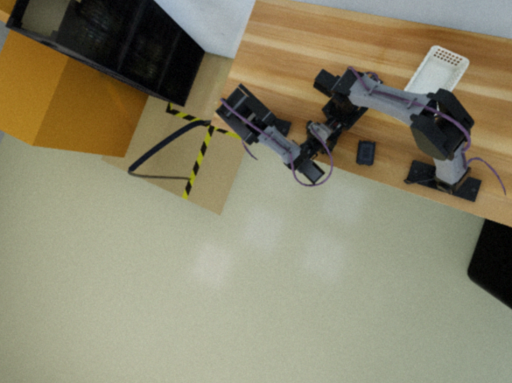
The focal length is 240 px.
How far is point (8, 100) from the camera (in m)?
1.46
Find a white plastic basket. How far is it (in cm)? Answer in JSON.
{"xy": [428, 77], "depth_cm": 84.1}
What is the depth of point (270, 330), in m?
1.57
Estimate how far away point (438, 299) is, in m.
1.39
